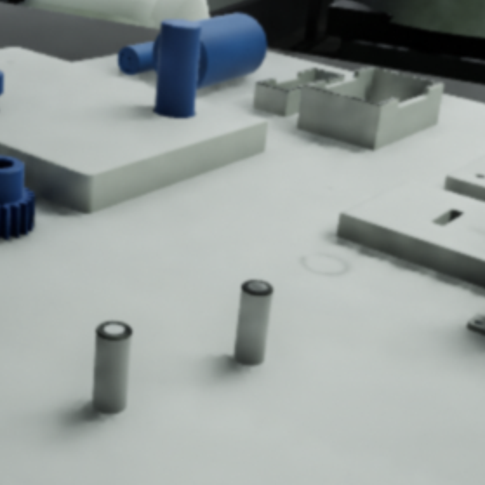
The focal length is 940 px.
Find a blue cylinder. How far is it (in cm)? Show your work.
Position in the image: (171, 61)
Edges: (174, 118), (181, 19)
Size in pixels = √((181 - 174)² + (118 - 19)²) = 99 px
True size ≈ 3.8 cm
Depth = focal length × true size / size in pixels = 940 × 3.8 / 99 = 36.1 cm
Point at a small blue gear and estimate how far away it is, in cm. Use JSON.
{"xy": [4, 199], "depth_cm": 27.9}
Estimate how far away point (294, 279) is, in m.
0.275
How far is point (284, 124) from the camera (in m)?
0.427
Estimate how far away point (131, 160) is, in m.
0.318
